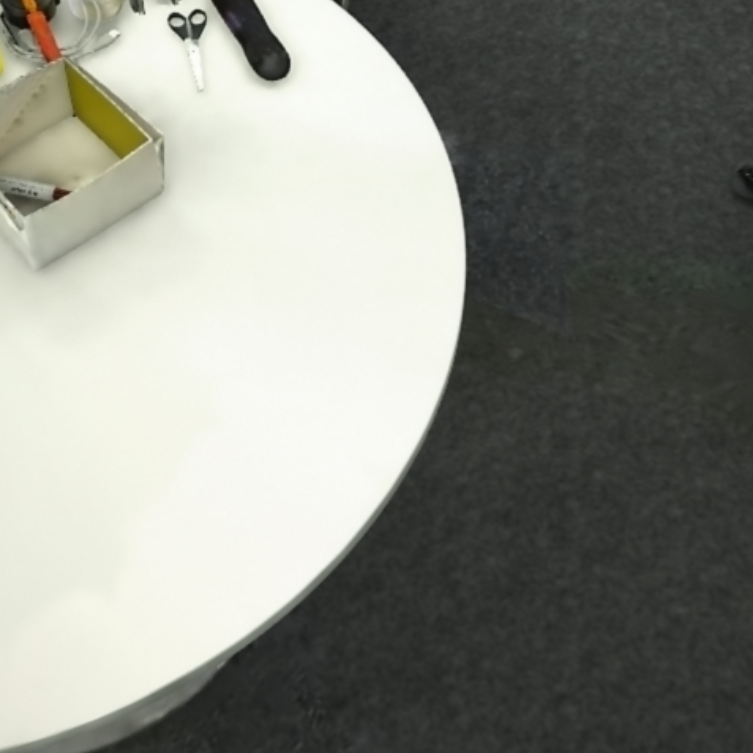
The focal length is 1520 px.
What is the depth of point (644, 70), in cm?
293.9
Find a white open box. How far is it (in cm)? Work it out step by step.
Pixel: (112, 177)
Endpoints: (10, 82), (105, 230)
Apparent size = sqrt((105 - 10)^2 + (230 - 82)^2) = 176 px
Real size: about 21.3 cm
Distance from the camera = focal length * real size / apparent size = 1520 * 21.3 / 176 = 184.0 cm
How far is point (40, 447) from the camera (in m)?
1.598
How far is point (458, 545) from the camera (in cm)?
231.2
